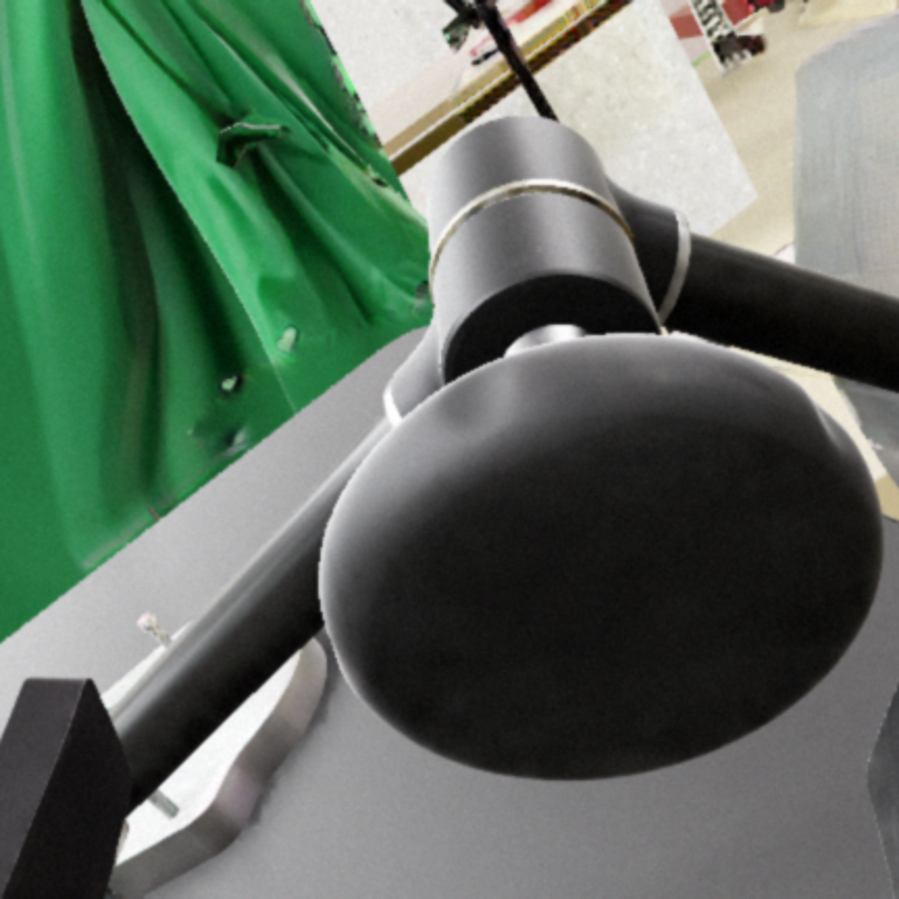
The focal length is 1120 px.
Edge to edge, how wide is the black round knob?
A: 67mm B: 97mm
A

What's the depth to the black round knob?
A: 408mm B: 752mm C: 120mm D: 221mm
C

